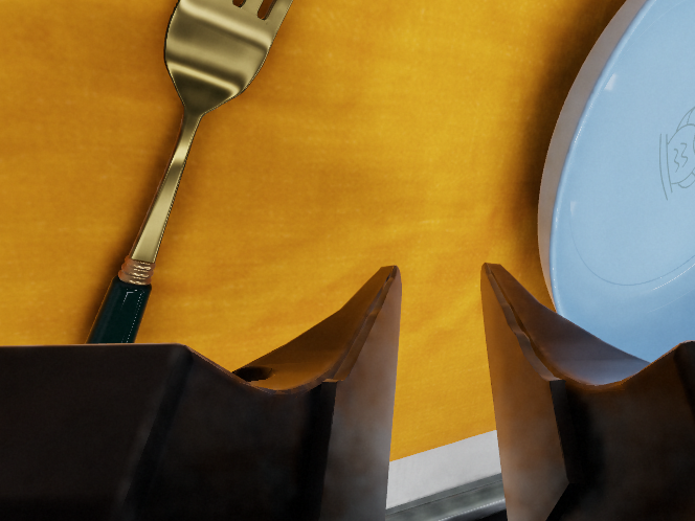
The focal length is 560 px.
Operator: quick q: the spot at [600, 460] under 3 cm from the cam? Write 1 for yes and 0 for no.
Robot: 0
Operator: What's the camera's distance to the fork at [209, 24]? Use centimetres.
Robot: 14.9 cm
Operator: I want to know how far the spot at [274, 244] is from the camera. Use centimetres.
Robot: 18.8 cm
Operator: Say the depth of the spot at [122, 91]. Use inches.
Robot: 6.1 in
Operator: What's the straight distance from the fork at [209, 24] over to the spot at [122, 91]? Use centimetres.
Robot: 2.8 cm
